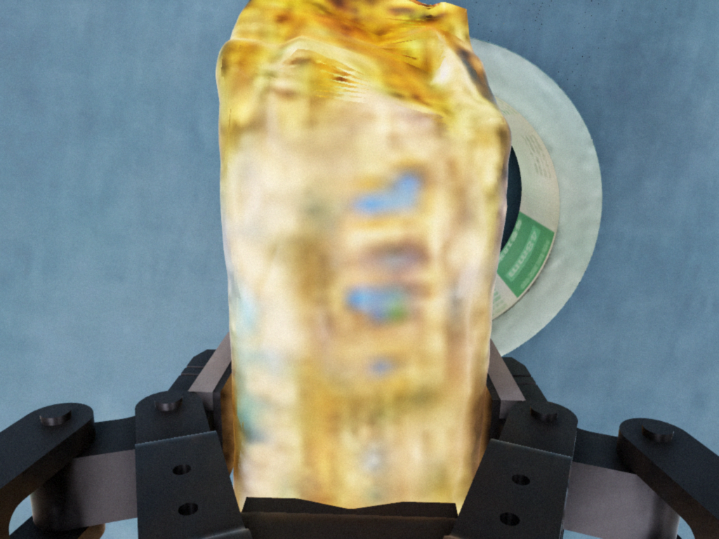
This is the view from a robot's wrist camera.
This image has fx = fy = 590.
> Of the point at (128, 290) and the point at (38, 421), is the latter farther from the camera?
no
> How far from the camera would you say the point at (17, 448) is?
~9.6 centimetres
> The point at (135, 149) and the point at (499, 427): which is further from the camera?
the point at (135, 149)
> Next, the distance between the point at (135, 149) and the point at (17, 448).
~13.8 centimetres
